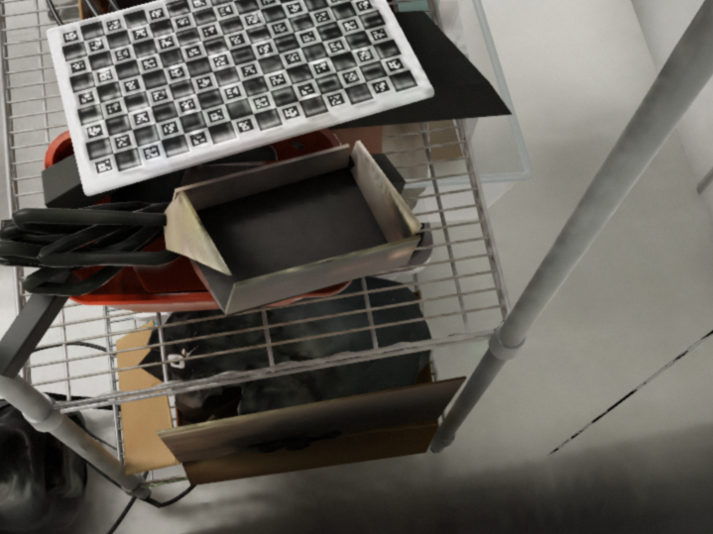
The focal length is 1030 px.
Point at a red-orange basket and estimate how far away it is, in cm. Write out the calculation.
Pixel: (161, 263)
Edge pixels: (26, 292), (401, 192)
Span in pixels = sqrt((401 - 26)^2 + (292 - 192)^2) = 388 px
Physical span ≈ 31.9 cm
Depth = focal length * physical span / span in pixels = 1030 * 31.9 / 388 = 84.7 cm
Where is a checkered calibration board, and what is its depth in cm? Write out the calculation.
Pixel: (145, 90)
Edge pixels: (65, 113), (395, 19)
Span in pixels = sqrt((395 - 65)^2 + (113 - 19)^2) = 343 px
Physical span ≈ 29.5 cm
Depth = focal length * physical span / span in pixels = 1030 * 29.5 / 343 = 88.6 cm
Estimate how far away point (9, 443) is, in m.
1.438
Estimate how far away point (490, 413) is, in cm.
182.6
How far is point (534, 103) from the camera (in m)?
2.053
